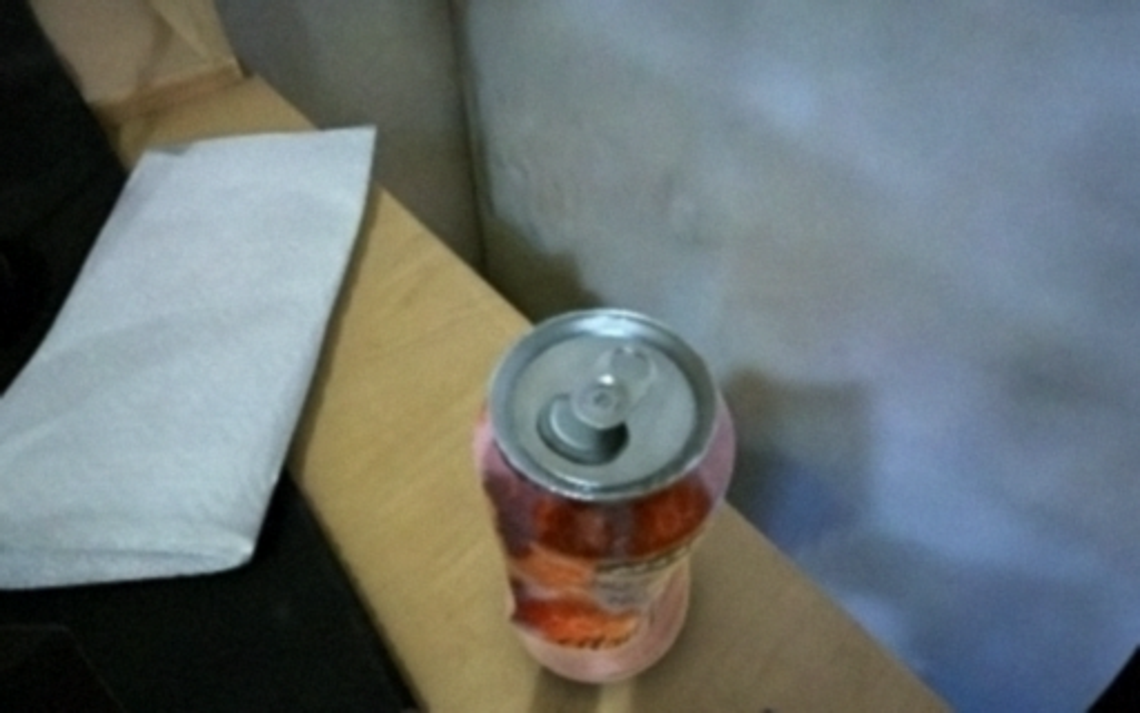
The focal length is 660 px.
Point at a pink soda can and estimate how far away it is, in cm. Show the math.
Position in the image: (582, 524)
Edge pixels: (474, 452), (707, 529)
Size in pixels = √((707 − 474)² + (529 − 452)²) = 245 px
Physical size ≈ 5.7 cm
Distance = focal length × physical size / size in pixels = 660 × 5.7 / 245 = 15.4 cm
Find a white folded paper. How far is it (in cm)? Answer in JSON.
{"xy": [212, 255], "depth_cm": 35.5}
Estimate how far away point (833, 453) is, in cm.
72.3
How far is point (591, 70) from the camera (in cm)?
71.9
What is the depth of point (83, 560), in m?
0.243
